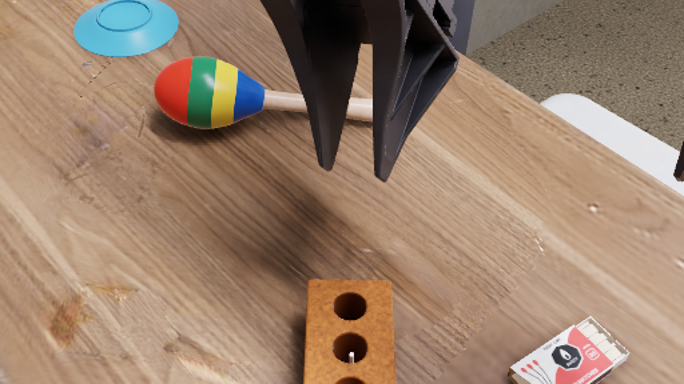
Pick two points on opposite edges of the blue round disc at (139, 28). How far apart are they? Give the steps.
Physical span ≈ 9.5 cm
Edge pixels: (73, 28), (177, 28)
Span in pixels = 177 − 73 = 104 px
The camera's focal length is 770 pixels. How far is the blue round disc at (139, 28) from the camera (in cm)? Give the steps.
Distance from the camera = focal length × physical span / span in pixels = 770 × 9.5 / 104 = 70.3 cm
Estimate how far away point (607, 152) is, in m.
0.620
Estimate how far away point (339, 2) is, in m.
0.403
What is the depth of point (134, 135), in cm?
62.0
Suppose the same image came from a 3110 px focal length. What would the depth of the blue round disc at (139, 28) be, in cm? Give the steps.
Distance from the camera = focal length × physical span / span in pixels = 3110 × 9.5 / 104 = 284.1 cm
